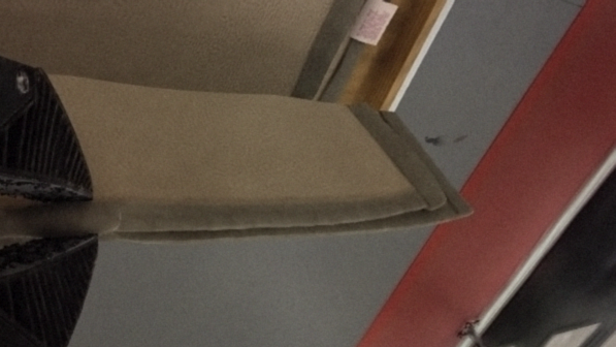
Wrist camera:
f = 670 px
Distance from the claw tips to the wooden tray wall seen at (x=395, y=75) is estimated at 283 millimeters.
